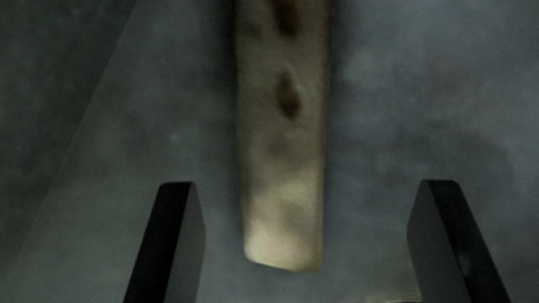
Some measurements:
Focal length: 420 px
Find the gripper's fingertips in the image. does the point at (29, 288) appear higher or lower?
lower

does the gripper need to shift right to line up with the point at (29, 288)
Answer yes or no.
no

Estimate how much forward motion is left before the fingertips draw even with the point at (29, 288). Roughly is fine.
4 cm

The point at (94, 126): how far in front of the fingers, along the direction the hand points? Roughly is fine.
5 cm

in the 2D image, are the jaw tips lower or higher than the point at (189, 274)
higher

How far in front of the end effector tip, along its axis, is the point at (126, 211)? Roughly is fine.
5 cm

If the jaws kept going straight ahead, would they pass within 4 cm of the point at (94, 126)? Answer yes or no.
no

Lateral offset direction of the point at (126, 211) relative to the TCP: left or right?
left

